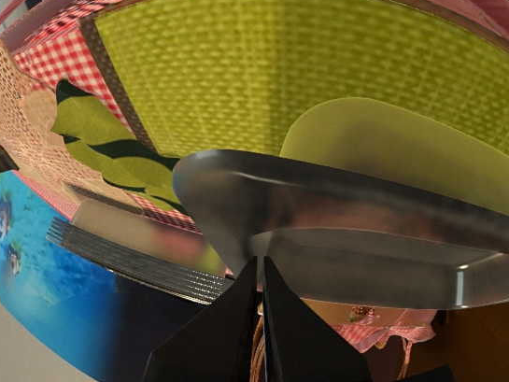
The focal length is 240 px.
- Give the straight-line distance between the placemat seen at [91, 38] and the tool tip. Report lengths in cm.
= 15.6
